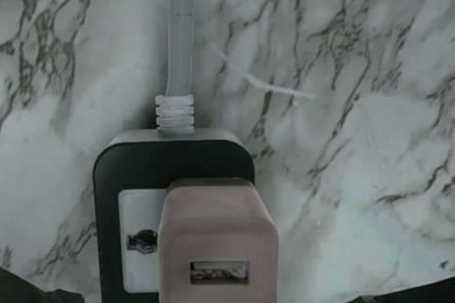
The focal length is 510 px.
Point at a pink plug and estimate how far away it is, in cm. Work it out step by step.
Position in the image: (213, 265)
Edges: (158, 282), (277, 282)
Size in pixels = 277 − 158 = 119 px
Real size ≈ 2.6 cm
Depth = focal length × real size ÷ size in pixels = 510 × 2.6 ÷ 119 = 11.1 cm
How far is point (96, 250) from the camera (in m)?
0.19
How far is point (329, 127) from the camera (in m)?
0.18
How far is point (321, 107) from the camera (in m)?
0.18
